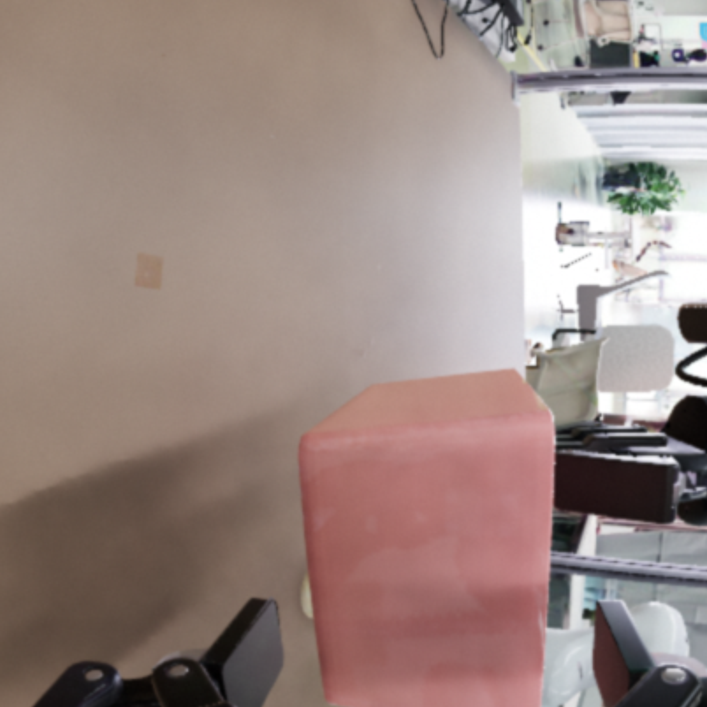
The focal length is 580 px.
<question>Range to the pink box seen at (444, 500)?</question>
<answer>~15 centimetres</answer>
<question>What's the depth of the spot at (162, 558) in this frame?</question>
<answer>~41 centimetres</answer>
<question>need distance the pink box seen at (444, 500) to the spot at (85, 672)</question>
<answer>~10 centimetres</answer>
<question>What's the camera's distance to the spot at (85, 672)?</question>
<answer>~10 centimetres</answer>
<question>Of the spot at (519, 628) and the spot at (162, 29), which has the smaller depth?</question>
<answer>the spot at (519, 628)</answer>
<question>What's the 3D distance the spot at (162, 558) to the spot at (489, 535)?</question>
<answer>~34 centimetres</answer>
